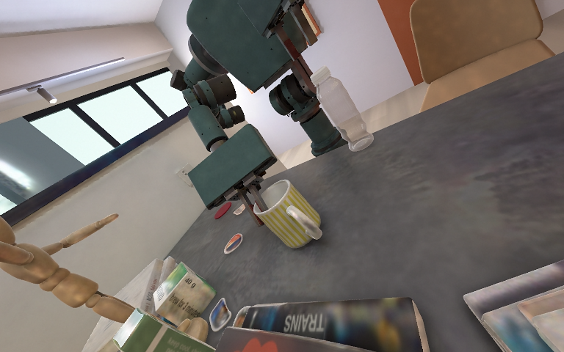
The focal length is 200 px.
Question: Measure how far the yellow striped mug located at [302, 221] and the translucent water bottle located at [344, 117] are from each other. Answer in centimeters. Tell me briefly.
Answer: Roughly 26.2 cm.

Question: Tell me which of the yellow striped mug located at [302, 221] and the spot at pixel [220, 153] sits nearer to the lens. Tell me briefly.
Answer: Should be the yellow striped mug located at [302, 221].

Question: Depth comparison between the spot at pixel [274, 65] and the translucent water bottle located at [344, 117]: which is farther? Answer in a sentence.
Answer: I'd go with the spot at pixel [274, 65].

Question: Estimate depth: the spot at pixel [200, 15]. Answer in centimeters. Tell me briefly.
Answer: Roughly 60.5 cm from the viewpoint.

Question: Checking: how far is the spot at pixel [51, 245] from my camera right now? Answer in centimeters. Tell me briefly.
Answer: About 28.8 cm.

Question: Of the two, the spot at pixel [489, 109] and the spot at pixel [478, 343], which is closest to the camera? Tell me briefly.
Answer: the spot at pixel [478, 343]

Question: Not the pixel distance, the real one: how far is the spot at pixel [200, 15] from the spot at pixel [274, 65]? Answer in centimeters. Tell me briefly.
Answer: Roughly 25.9 cm.

